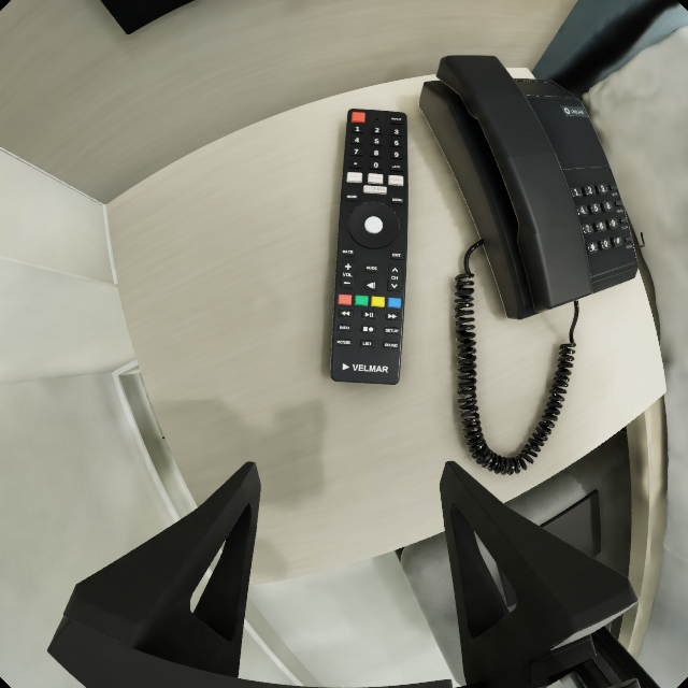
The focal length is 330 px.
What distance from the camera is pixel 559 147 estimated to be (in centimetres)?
18.3

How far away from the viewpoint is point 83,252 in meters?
0.197

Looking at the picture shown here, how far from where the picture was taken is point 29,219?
13.9 cm

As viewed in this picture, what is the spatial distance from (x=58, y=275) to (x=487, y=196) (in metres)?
0.302

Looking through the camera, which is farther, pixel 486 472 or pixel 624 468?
pixel 624 468

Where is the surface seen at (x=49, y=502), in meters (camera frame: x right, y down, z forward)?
(-0.394, 0.213, 0.280)

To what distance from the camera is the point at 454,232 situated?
228 mm

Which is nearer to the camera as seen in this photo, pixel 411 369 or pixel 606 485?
pixel 411 369

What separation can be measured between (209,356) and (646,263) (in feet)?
1.550

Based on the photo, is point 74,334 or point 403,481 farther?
point 74,334

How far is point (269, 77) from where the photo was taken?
185 mm

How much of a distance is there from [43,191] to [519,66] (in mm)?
452

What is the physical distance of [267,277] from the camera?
0.755ft

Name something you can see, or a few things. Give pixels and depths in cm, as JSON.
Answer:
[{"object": "black tv remote", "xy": [378, 317], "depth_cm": 21.0}, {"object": "black telephone", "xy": [477, 81], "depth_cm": 15.9}]

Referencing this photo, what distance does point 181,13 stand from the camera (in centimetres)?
10.1

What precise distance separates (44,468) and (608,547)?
92.1 cm

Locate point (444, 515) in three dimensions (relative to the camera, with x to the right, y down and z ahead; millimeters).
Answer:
(36, 61, 103)

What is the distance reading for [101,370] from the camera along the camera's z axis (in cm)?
47.8
